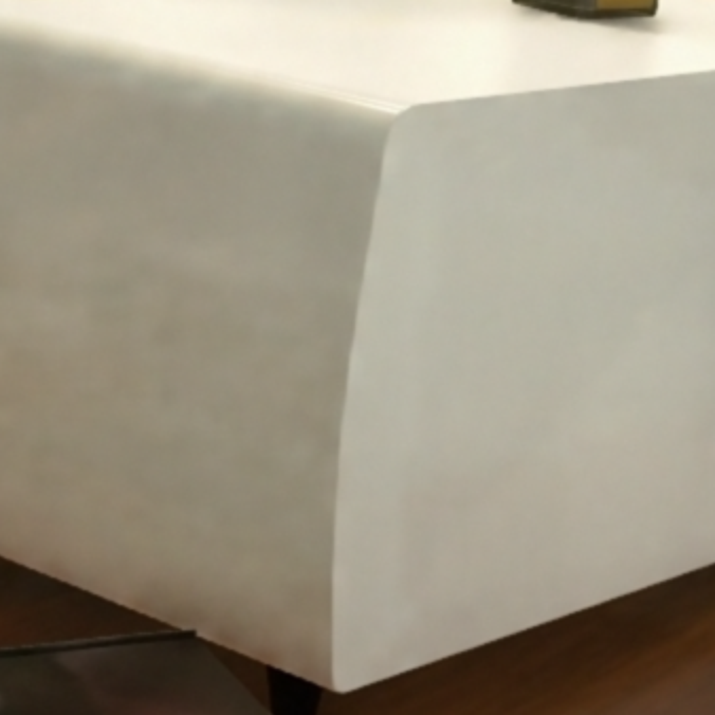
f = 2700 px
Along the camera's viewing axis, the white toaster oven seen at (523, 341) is eight hundred fifty-eight millimetres out.
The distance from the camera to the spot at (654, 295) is nine hundred ten millimetres.
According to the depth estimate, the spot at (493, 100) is eight hundred seventeen millimetres from the camera.
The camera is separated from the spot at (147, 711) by seven hundred eighty-four millimetres.
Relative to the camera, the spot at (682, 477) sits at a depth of nine hundred forty-nine millimetres.
